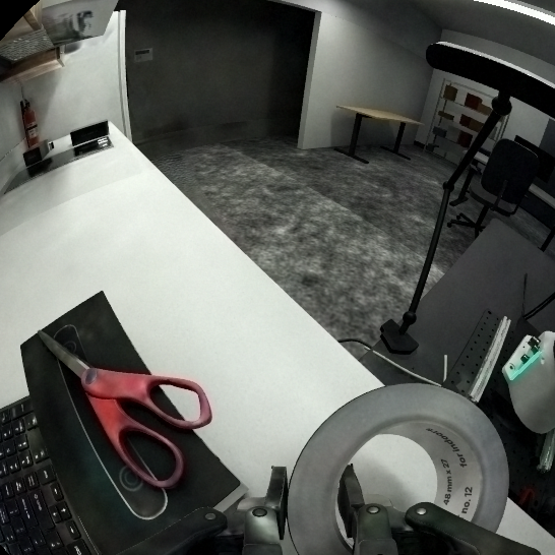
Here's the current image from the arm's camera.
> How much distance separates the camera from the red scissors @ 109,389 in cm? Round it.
Around 14 cm.
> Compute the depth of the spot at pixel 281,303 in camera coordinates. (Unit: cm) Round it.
Around 32 cm.
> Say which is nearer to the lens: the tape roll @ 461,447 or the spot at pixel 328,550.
The spot at pixel 328,550.
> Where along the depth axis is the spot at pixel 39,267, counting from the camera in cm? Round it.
Around 34 cm.
